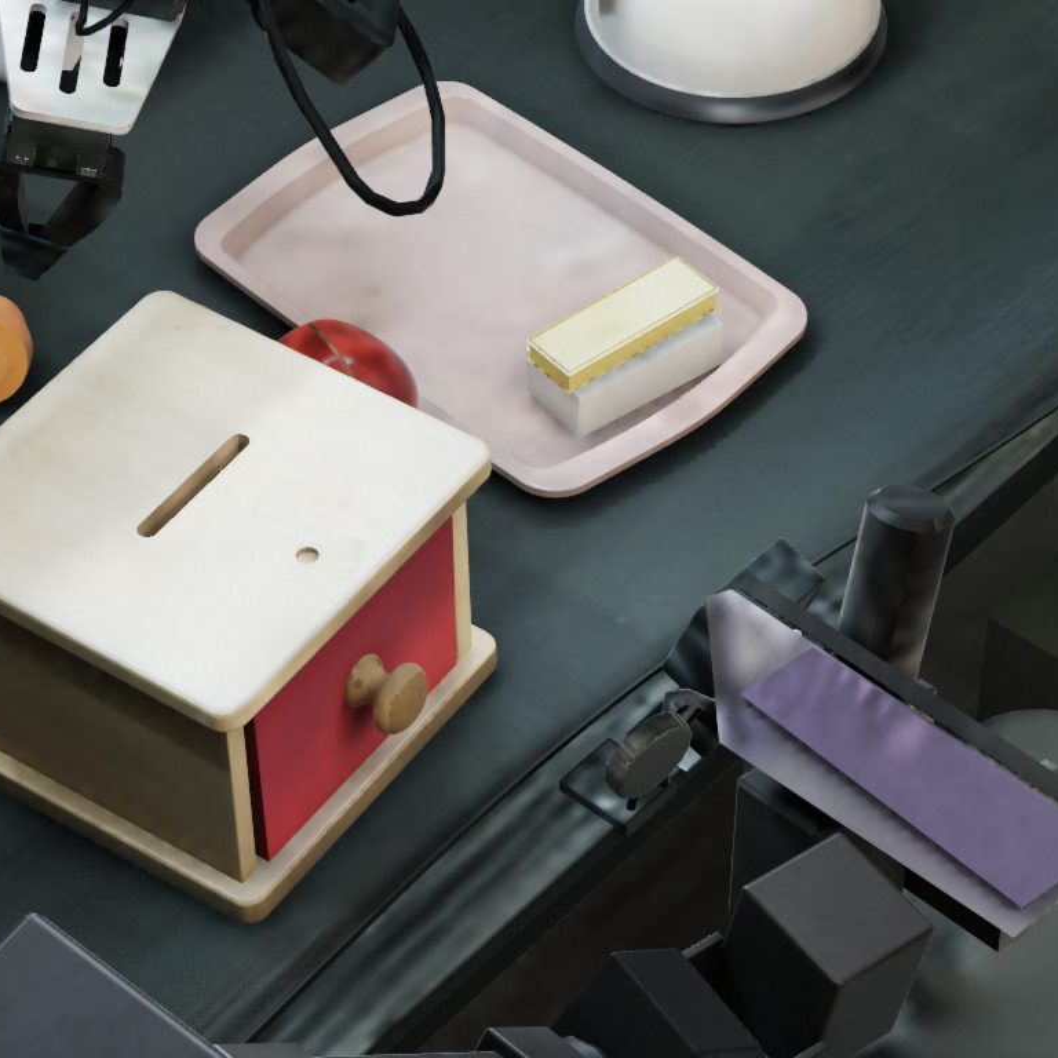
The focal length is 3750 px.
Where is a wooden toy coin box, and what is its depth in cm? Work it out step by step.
Pixel: (263, 674)
Edges: (66, 825), (322, 363)
Apparent span = √((322 - 66)² + (825 - 363)²) = 528 px
Real span ≈ 18.4 cm
Depth = focal length × real span / apparent span = 3750 × 18.4 / 528 = 130.7 cm
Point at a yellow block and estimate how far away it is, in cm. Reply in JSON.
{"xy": [659, 317], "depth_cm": 143.2}
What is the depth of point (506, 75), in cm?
159.6
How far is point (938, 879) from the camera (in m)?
0.989
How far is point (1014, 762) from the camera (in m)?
0.988
